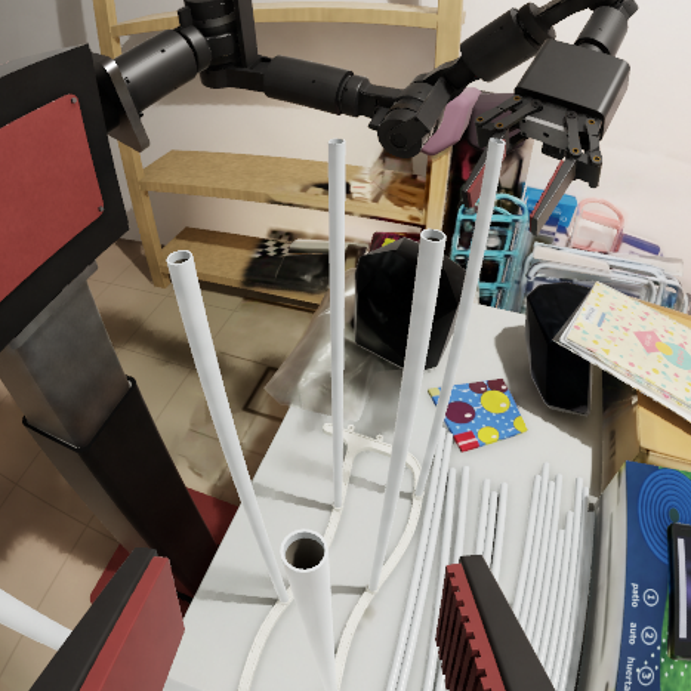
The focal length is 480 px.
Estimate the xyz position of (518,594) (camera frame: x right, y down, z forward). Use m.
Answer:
(0.220, 0.314, 0.526)

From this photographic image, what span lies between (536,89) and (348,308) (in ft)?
1.941

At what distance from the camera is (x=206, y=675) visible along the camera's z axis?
1.505ft

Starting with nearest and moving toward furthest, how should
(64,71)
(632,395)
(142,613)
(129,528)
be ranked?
(142,613)
(64,71)
(632,395)
(129,528)

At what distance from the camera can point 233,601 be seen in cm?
53.1

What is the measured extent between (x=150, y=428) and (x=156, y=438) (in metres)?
0.033

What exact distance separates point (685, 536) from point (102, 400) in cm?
80.7

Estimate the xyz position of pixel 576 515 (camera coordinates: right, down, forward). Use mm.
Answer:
(329, 242, 602)

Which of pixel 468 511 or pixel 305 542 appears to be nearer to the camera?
pixel 305 542

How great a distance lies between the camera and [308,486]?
657mm

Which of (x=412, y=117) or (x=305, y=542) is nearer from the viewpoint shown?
(x=305, y=542)

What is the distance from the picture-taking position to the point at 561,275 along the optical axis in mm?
1510

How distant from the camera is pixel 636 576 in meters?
0.429

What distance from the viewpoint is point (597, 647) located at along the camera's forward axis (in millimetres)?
432

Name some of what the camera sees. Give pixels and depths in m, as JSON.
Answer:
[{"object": "white rod", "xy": [489, 203], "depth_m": 0.329}, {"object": "blue hose box", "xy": [634, 560], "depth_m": 0.444}, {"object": "black container", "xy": [555, 381], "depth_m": 0.704}]

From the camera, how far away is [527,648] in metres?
0.059

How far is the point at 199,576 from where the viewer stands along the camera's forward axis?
107.9 cm

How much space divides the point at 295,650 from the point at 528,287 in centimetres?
134.2
